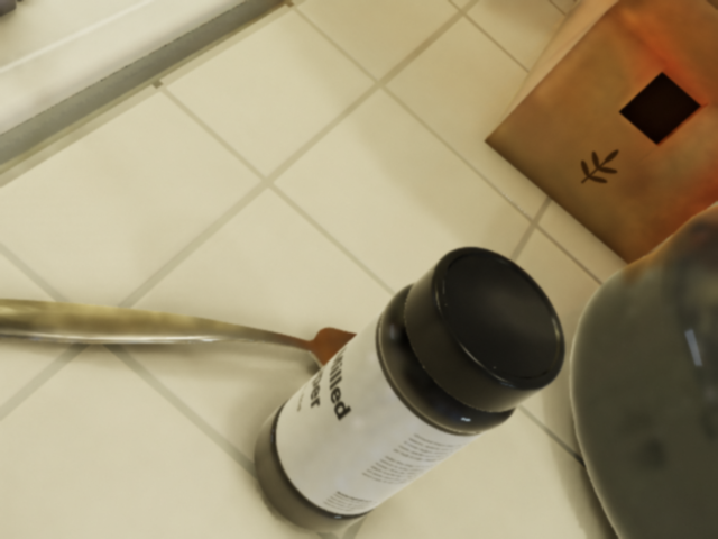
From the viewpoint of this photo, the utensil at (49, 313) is 0.265 m away.
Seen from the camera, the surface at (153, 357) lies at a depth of 0.282 m.
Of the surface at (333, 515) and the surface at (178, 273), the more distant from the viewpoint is the surface at (178, 273).
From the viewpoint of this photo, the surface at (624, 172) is 0.434 m away.
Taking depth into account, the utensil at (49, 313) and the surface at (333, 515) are 0.107 m apart.
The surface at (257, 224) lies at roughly 0.340 m from the camera.
